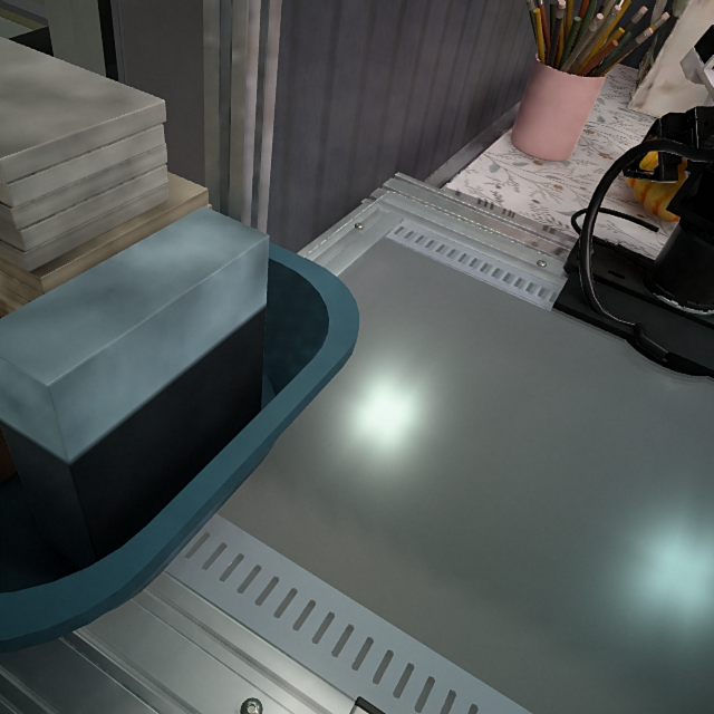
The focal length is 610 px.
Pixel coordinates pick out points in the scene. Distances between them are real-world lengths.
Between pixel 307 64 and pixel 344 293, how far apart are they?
18.0 cm

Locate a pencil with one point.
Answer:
[633,45]

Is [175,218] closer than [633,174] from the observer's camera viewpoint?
Yes

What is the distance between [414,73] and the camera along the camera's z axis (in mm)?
593

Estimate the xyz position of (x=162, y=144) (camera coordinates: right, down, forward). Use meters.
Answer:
(-0.086, -0.094, 0.270)

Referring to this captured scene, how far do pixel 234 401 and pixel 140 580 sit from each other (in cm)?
11.6

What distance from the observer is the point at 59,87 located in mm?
255

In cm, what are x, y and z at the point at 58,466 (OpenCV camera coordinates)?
(-11.0, 4.1, 22.6)

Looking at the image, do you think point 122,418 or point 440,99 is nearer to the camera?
point 122,418

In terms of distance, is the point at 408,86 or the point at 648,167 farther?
the point at 648,167

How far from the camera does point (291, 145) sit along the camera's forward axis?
1.457 feet

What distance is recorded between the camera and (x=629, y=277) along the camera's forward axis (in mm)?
550

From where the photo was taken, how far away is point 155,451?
0.27 m

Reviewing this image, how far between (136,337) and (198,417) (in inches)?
3.00

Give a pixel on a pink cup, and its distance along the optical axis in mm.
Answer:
(558, 123), 709 mm

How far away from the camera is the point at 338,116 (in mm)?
491

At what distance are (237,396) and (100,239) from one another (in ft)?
0.33

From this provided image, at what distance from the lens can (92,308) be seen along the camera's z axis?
222 mm

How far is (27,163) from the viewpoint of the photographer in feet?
0.71
